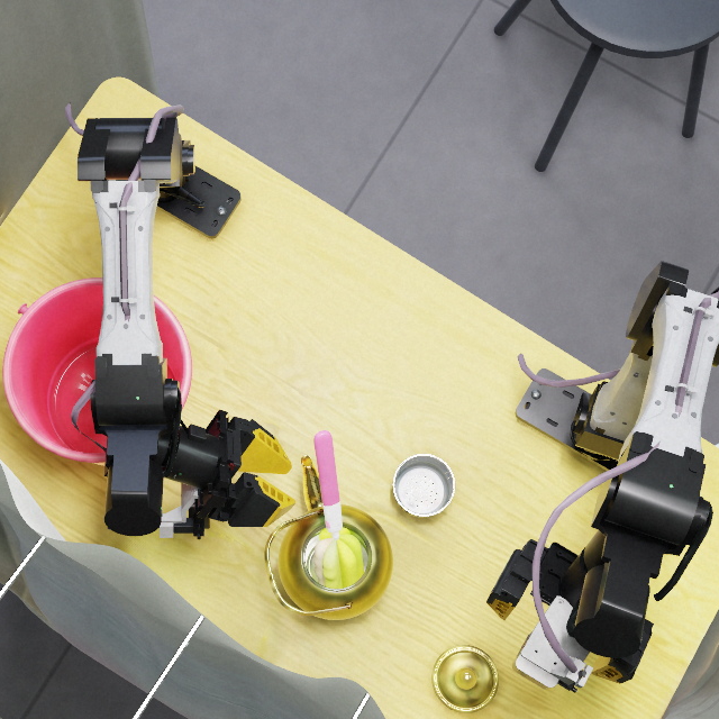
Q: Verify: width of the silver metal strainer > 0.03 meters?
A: yes
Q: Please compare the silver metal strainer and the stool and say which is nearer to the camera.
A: silver metal strainer
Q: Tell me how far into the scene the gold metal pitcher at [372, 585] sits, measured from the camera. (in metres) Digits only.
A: 1.78
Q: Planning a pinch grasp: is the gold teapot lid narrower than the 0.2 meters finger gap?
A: yes
